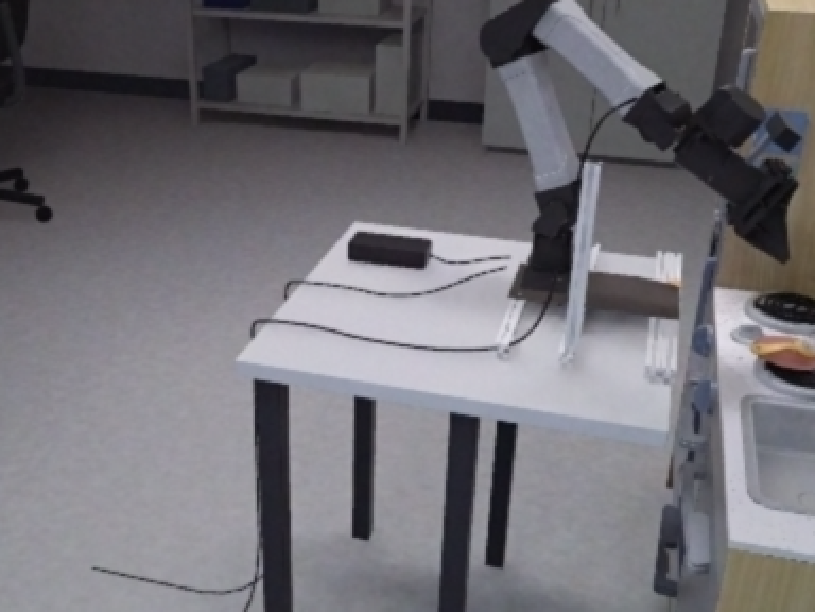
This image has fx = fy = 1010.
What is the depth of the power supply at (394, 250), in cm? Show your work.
True size ≈ 13.4 cm
Edges: (348, 245), (431, 254)
Size in pixels = sqrt((431 - 348)^2 + (254 - 245)^2) = 83 px
Depth = focal length * true size / size in pixels = 1010 * 13.4 / 83 = 163.1 cm
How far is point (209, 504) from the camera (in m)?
2.133
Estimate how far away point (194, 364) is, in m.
2.678
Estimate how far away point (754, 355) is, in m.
1.472
